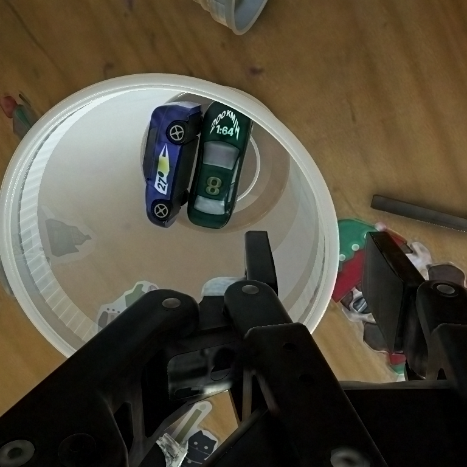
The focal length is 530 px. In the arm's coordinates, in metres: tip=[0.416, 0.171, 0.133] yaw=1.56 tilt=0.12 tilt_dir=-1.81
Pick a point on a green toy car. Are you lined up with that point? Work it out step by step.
Green toy car: pixel (215, 211)
Spot straight below the gripper: (307, 205)
Offset right in the image ~ -0.047 m
Offset up in the image ~ -0.027 m
Image right, in the arm's axes = (cos(yaw), sin(yaw)) = (cos(1.56), sin(1.56)) = (0.011, 1.000)
Image up, in the arm's axes = (-sin(yaw), cos(yaw)) = (-1.000, 0.011)
Move = offset right * image right + offset up * image up = -0.047 * (0.011, 1.000) + (-0.027) * (-1.000, 0.011) = (0.026, -0.047) m
Goal = tip + move = (0.416, 0.171) + (0.026, -0.047) = (0.442, 0.124) m
Distance to move = sqrt(0.026**2 + (-0.047)**2) = 0.054 m
Lined up (within 0.02 m)? 0.054 >= 0.02, so no
